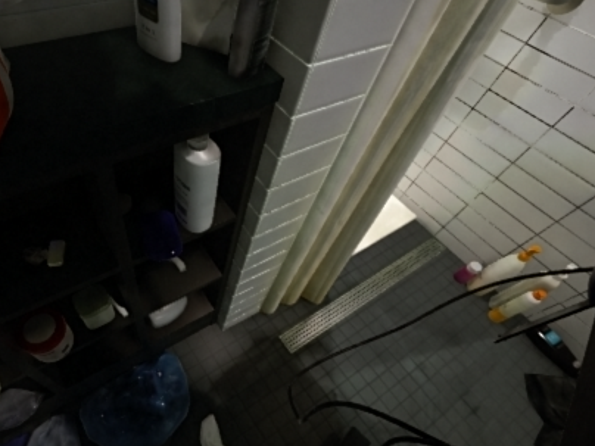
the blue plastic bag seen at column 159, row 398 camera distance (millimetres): 859
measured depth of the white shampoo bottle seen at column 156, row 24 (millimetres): 409
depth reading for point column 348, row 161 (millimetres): 688
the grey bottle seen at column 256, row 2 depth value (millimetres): 397
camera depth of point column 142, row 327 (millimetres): 782
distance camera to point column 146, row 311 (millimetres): 743
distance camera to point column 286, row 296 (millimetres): 1238
